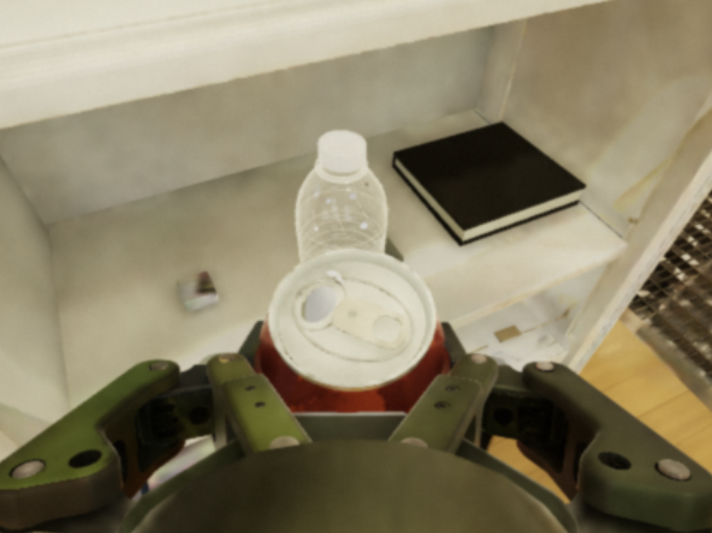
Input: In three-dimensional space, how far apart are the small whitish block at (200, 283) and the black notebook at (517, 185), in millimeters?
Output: 344 mm
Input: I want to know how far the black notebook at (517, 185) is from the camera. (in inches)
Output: 20.5 in
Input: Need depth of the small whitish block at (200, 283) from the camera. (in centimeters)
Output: 43.3 cm
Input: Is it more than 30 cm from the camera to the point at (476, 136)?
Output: yes
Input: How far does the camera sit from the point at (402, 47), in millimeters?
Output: 559 mm
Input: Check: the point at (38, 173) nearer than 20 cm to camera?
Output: no
